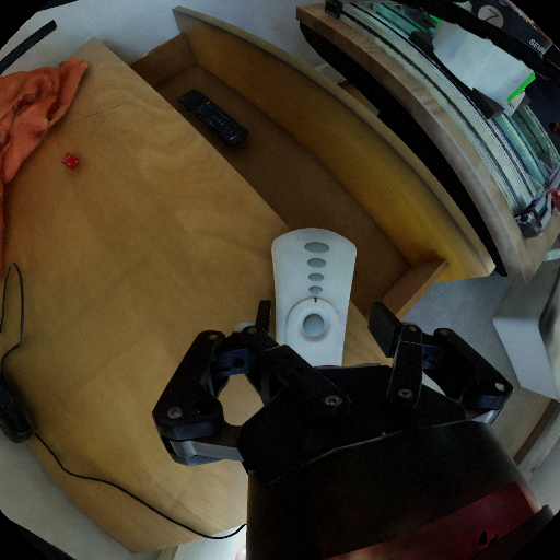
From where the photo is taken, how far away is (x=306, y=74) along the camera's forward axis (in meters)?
0.262

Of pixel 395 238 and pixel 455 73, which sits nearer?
pixel 455 73

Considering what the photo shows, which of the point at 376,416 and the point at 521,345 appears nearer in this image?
the point at 376,416

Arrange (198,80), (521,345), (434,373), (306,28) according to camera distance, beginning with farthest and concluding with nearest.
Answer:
(521,345) → (198,80) → (306,28) → (434,373)

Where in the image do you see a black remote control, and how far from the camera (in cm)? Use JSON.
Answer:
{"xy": [190, 100], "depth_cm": 41.3}

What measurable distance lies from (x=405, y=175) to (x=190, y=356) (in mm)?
313

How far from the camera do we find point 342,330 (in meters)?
0.160

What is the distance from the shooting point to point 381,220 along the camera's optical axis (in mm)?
404

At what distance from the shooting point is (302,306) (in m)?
0.158

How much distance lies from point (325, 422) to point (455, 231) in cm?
30.2

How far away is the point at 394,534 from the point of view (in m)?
0.020

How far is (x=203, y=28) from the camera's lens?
29.9 centimetres

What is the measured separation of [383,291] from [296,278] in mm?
305

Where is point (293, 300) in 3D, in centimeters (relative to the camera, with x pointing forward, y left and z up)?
(16.0, -0.9, -1.3)

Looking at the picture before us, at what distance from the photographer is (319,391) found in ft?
0.242

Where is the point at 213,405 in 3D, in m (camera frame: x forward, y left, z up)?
(0.071, 0.021, -0.040)

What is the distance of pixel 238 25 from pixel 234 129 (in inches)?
19.87

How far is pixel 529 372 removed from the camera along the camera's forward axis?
31.11 inches
